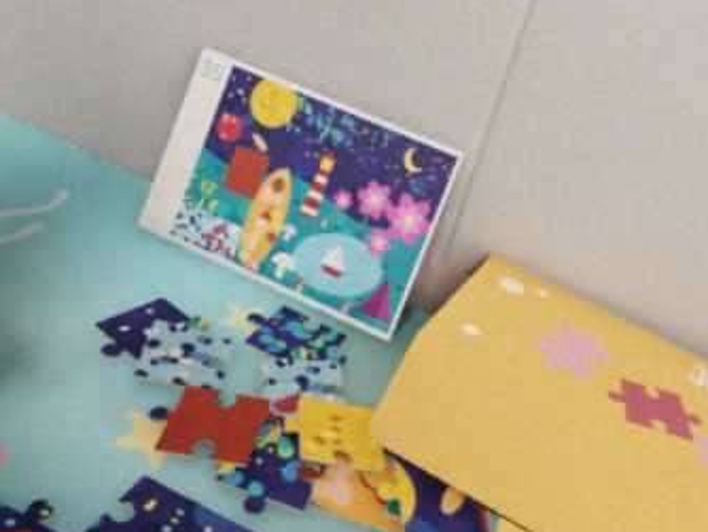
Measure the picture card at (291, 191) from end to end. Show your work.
Real size ≈ 17.7 cm
Opposite edges: (170, 142), (425, 247)
Size in the image = sqrt((425 - 170)^2 + (247 - 142)^2) = 276 px
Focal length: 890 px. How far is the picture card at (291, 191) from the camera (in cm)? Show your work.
Distance = focal length * real size / size in the image = 890 * 17.7 / 276 = 57.1 cm
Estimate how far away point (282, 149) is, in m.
0.553
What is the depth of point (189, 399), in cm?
45.5
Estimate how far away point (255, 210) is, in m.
0.559
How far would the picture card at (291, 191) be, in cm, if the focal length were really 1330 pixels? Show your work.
Distance = focal length * real size / size in the image = 1330 * 17.7 / 276 = 85.3 cm
